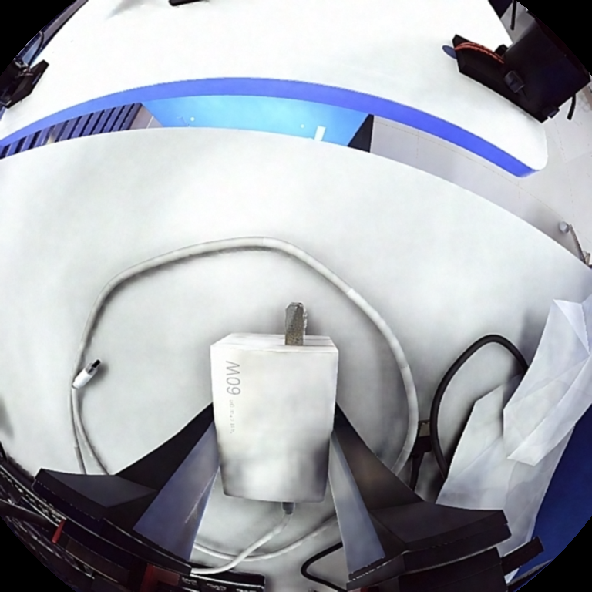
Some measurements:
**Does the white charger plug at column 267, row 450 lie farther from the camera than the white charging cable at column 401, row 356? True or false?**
false

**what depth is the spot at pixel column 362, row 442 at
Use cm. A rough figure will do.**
7 centimetres

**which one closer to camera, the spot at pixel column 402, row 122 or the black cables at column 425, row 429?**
the black cables at column 425, row 429

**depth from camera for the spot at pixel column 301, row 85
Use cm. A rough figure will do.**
12 centimetres

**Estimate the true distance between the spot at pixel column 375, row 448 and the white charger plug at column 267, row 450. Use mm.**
65 millimetres

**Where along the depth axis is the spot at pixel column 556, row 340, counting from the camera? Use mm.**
72 millimetres

